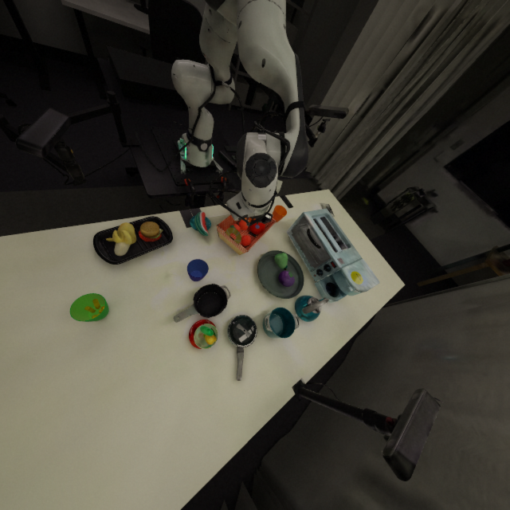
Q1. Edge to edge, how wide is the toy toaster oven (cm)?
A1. About 25.0 cm

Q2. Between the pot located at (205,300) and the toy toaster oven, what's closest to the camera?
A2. The pot

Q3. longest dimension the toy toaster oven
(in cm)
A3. About 44.1 cm

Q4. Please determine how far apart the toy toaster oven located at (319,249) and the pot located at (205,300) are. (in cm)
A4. About 56.2 cm

